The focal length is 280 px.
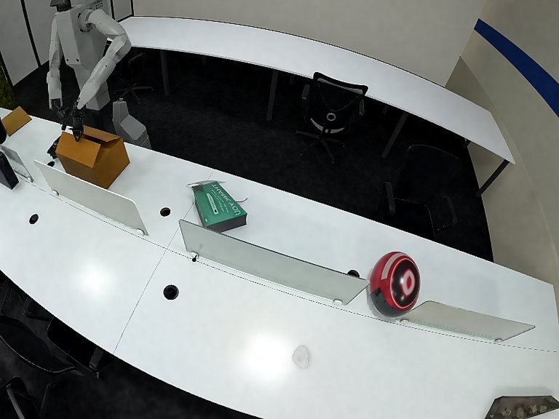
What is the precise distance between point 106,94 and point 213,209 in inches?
59.42

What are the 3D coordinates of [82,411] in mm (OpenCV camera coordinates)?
(-1378, 1414, 1268)

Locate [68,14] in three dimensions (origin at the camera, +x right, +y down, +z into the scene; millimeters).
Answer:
(-1358, -1260, 1142)

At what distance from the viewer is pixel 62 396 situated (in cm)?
128.0

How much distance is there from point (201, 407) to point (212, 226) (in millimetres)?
1242

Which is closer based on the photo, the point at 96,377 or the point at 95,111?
the point at 96,377

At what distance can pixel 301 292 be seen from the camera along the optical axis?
132.5cm

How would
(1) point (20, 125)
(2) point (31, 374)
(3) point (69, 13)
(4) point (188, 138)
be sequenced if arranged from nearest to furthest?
(3) point (69, 13) → (2) point (31, 374) → (1) point (20, 125) → (4) point (188, 138)

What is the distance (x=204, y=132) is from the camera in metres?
3.018

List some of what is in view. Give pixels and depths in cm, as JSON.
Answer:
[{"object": "office chair", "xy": [70, 339], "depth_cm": 120.9}, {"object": "frosted divider", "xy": [92, 196], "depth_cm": 126.0}, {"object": "flat brown cardboard sheet", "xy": [19, 114], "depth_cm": 183.7}]

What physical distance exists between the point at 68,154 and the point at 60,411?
181.1 centimetres

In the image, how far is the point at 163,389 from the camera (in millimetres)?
1518

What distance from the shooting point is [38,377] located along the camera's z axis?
129.8cm

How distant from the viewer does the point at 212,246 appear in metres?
1.226

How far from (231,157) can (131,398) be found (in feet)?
7.749

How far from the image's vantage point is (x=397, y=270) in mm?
1200

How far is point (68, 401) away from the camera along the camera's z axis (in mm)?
1273

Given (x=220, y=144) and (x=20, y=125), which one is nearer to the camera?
(x=20, y=125)
